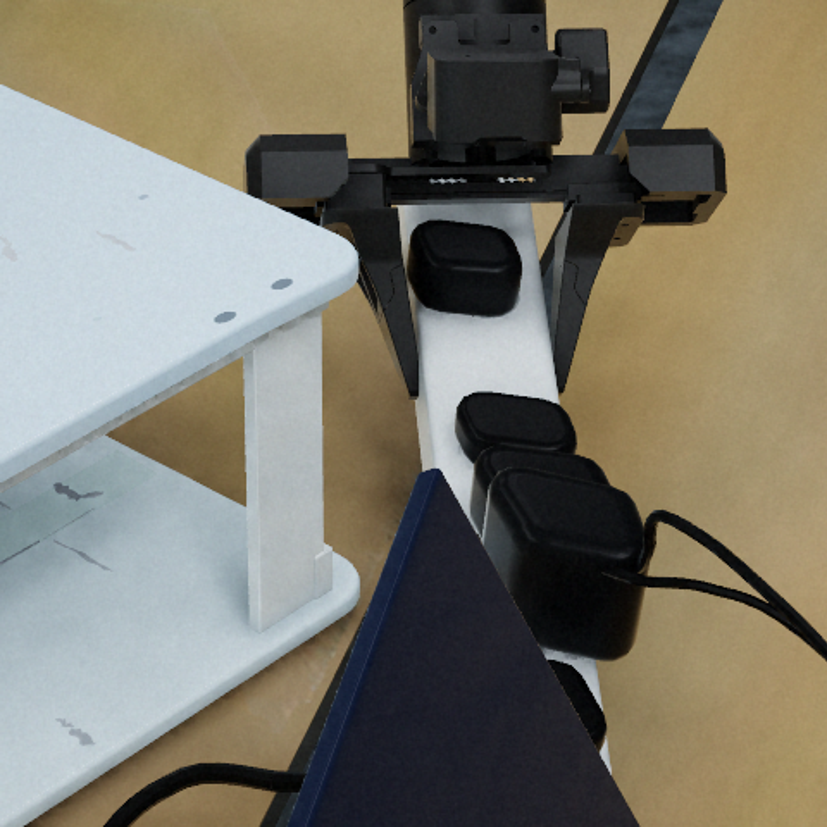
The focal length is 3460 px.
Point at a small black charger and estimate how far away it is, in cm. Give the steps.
Location: (453, 283)
Edge pixels: (406, 262), (521, 275)
Size in pixels = √((521 − 406)² + (275 − 262)²) = 116 px
Physical size ≈ 4.7 cm
Depth = focal length × physical size / size in pixels = 3460 × 4.7 / 116 = 140.2 cm
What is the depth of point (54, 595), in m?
1.31
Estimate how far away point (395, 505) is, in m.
1.39
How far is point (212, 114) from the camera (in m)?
1.67
